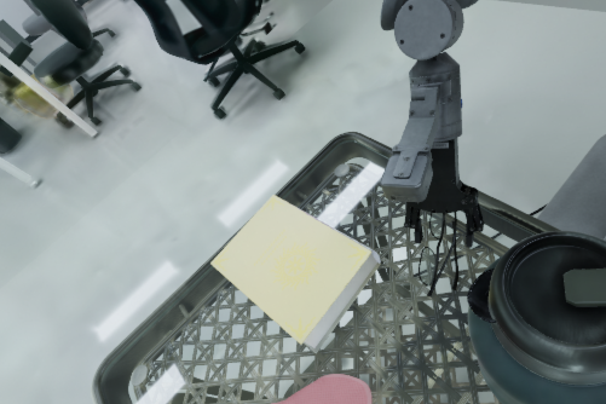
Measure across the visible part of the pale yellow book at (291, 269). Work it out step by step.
Physical size ≈ 15.4 cm
Edges: (262, 309), (325, 223)
Apparent size = √((325 - 262)² + (309 - 223)²) = 107 px
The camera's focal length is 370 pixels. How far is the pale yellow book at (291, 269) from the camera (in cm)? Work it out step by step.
Depth = focal length × physical size / apparent size = 370 × 15.4 / 107 = 53.3 cm
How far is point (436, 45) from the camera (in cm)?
36.8
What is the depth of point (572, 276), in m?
0.25
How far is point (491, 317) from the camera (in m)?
0.28
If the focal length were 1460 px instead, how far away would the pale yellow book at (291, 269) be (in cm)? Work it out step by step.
Depth = focal length × physical size / apparent size = 1460 × 15.4 / 107 = 210.1 cm
